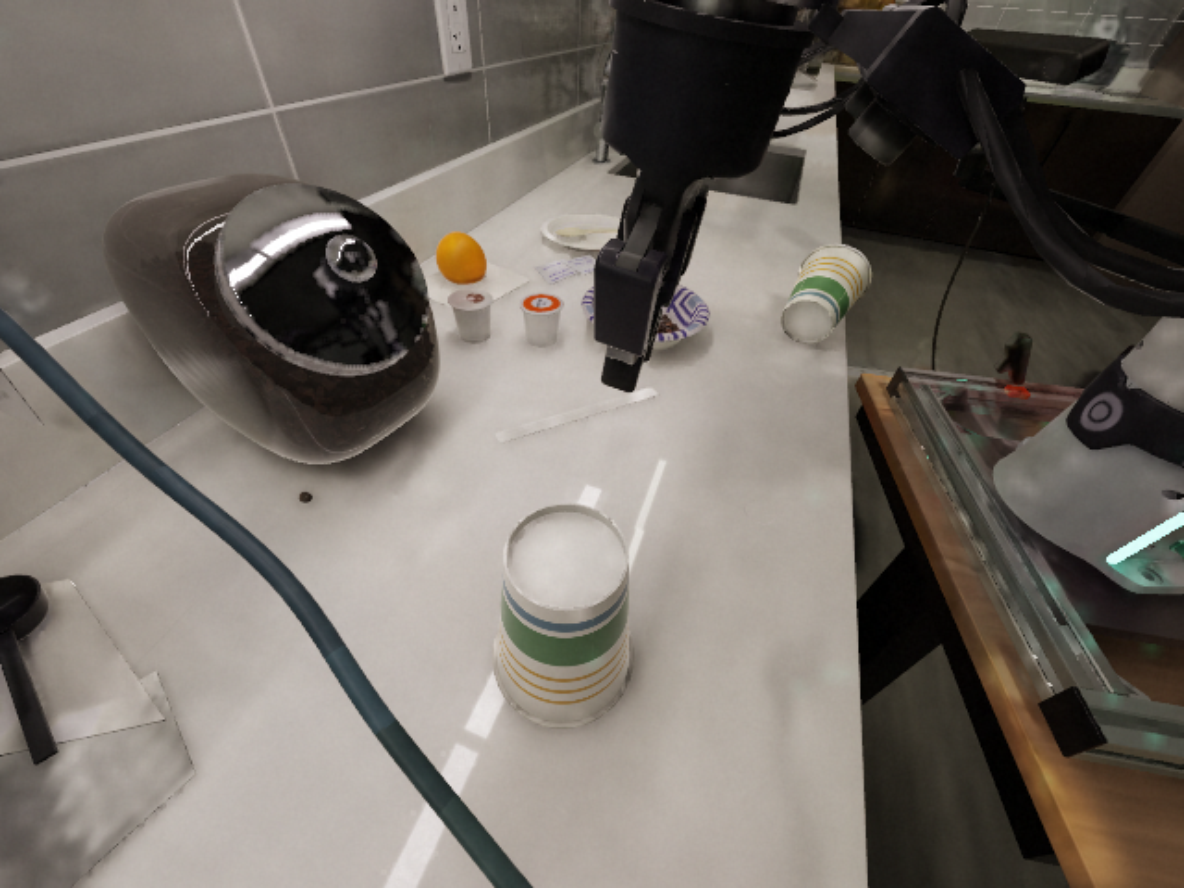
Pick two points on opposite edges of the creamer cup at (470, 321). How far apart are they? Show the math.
True span ≈ 6.2 cm
Endpoints: (470, 288), (470, 343)
Span in pixels = 343 - 288 = 55 px
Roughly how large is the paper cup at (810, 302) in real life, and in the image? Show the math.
True span ≈ 13.4 cm
Endpoints: (785, 332), (857, 249)
Span in pixels = √((857 - 785)² + (332 - 249)²) = 110 px
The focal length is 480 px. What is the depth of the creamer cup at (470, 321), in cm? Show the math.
Distance from the camera = focal length × true span / span in pixels = 480 × 6.2 / 55 = 54.1 cm
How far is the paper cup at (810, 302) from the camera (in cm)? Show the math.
Distance from the camera = focal length × true span / span in pixels = 480 × 13.4 / 110 = 58.5 cm
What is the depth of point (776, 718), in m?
0.28
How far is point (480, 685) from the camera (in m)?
0.29
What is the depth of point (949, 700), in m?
1.13
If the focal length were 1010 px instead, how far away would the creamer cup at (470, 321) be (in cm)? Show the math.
Distance from the camera = focal length × true span / span in pixels = 1010 × 6.2 / 55 = 113.9 cm
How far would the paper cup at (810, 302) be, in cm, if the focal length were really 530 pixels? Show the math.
Distance from the camera = focal length × true span / span in pixels = 530 × 13.4 / 110 = 64.6 cm
